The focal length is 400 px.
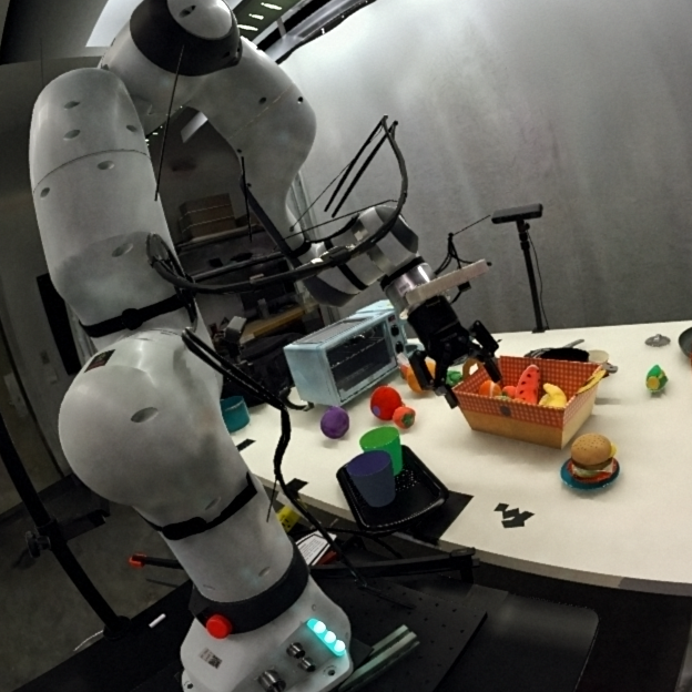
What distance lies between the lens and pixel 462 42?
1.314m

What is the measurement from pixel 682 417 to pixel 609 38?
4.649ft

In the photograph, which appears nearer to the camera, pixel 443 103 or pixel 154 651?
pixel 154 651

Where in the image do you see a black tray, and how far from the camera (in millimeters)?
(417, 481), 678 millimeters

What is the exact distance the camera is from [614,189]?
3.839 feet

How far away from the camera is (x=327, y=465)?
0.843 m

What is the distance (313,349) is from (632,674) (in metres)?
1.300

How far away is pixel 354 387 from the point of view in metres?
1.106

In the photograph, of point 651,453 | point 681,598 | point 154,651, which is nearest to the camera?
point 154,651

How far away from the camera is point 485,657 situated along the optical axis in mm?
327

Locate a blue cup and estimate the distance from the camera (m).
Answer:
[374,477], 0.613 m

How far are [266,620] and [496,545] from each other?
1.073 ft

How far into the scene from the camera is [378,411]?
3.120 ft

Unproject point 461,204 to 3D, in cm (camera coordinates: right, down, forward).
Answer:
(51.5, -63.1, 164.9)

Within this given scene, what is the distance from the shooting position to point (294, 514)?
26.65 inches

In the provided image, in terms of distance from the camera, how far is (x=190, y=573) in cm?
30.7

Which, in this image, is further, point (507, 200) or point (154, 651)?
point (507, 200)

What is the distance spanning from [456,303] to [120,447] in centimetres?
176.9

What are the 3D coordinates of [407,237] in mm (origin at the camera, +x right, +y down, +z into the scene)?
(87, -153, 545)
